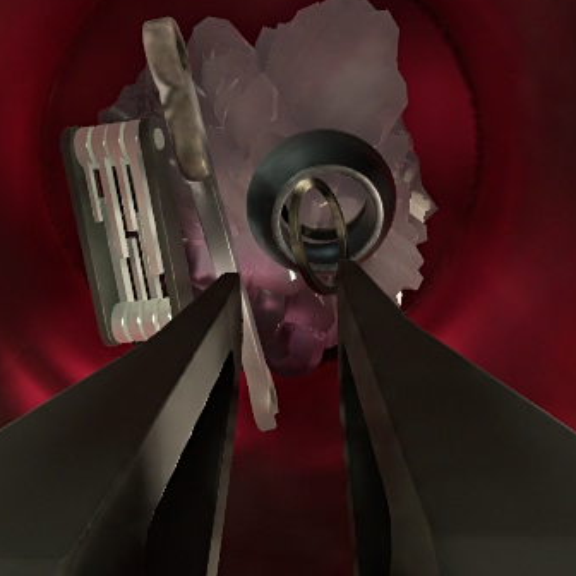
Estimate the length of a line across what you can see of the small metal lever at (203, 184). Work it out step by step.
Actual size ≈ 13.1 cm
Opposite edges: (156, 19), (273, 428)
Size in the image = √((273 − 156)² + (428 − 19)²) = 425 px
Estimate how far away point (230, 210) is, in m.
0.201
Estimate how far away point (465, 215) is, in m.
0.250
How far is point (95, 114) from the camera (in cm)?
22.8
